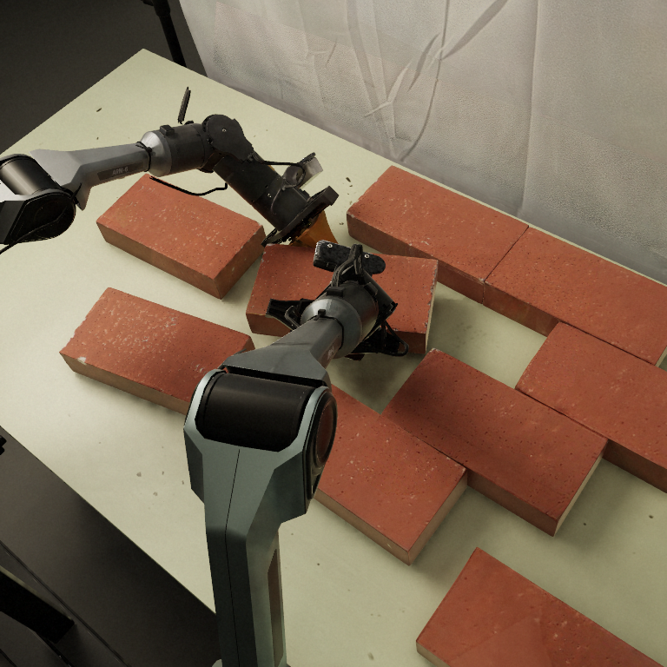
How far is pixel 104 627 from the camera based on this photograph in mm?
1630

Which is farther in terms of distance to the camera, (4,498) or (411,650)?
(4,498)

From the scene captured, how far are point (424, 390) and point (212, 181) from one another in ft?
1.823

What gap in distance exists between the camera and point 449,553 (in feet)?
2.884

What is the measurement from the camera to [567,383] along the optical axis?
36.64 inches

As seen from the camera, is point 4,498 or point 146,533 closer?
point 146,533

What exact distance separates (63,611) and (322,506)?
31.6cm

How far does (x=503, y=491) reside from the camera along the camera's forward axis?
2.850ft

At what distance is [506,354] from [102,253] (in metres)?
0.640

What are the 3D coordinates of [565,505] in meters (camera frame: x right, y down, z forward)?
(0.254, 0.188, 0.845)

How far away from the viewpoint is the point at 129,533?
3.078 ft

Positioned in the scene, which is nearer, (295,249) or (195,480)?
(195,480)

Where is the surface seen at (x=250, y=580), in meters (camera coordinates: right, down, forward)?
(-0.058, 0.172, 0.538)

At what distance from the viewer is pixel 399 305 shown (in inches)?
39.32

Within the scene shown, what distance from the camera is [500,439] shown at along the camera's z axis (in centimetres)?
89.8

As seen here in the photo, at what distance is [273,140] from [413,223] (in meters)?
0.351

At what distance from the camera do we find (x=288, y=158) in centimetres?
128.9

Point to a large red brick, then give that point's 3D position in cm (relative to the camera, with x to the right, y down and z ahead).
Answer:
(374, 452), at (4.8, 13.9, 90.8)
